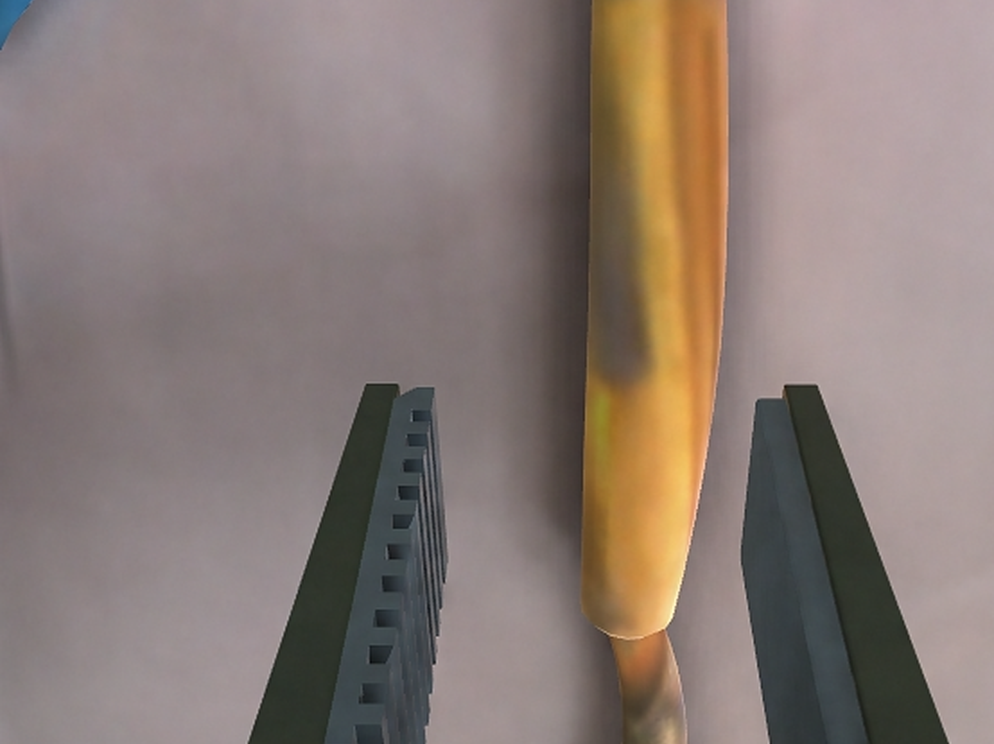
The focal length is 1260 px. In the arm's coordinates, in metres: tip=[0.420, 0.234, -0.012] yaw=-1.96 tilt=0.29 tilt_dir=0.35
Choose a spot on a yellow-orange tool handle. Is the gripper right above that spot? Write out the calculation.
Yellow-orange tool handle: pixel (650, 101)
Going straight down, the gripper lands at: (631, 378)
Gap right in the image: about 0.003 m
Gap up in the image: about 0.036 m
Image right, in the arm's axes = (cos(yaw), sin(yaw)) = (cos(-1.96), sin(-1.96)) = (-0.379, -0.925)
Image up, in the arm's axes = (-sin(yaw), cos(yaw)) = (0.925, -0.379)
Move = gap right * image right + gap up * image up = 0.003 * (-0.379, -0.925) + 0.036 * (0.925, -0.379) = (0.032, -0.016) m
Goal = tip + move = (0.420, 0.234) + (0.032, -0.016) = (0.452, 0.218) m
Distance to move = sqrt(0.032^2 + (-0.016)^2) = 0.036 m
Lined up (within 0.02 m)? 0.036 >= 0.02, so no
